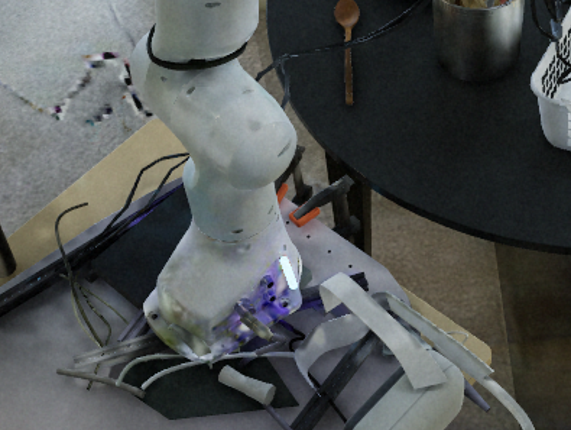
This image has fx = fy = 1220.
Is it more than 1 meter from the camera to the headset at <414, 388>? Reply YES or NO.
YES.
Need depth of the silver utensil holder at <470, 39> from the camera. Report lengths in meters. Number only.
1.79
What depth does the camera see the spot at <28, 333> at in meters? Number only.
1.69
